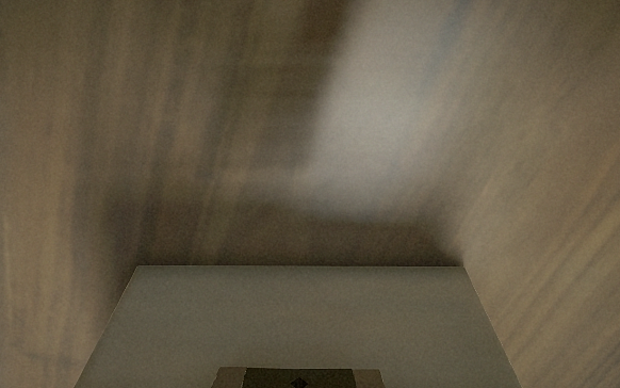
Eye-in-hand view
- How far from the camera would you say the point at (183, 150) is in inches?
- approx. 5.3 in
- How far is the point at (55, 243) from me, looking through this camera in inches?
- approx. 5.9 in
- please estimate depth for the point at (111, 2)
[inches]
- approx. 4.5 in
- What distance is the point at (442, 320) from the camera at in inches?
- approx. 5.2 in
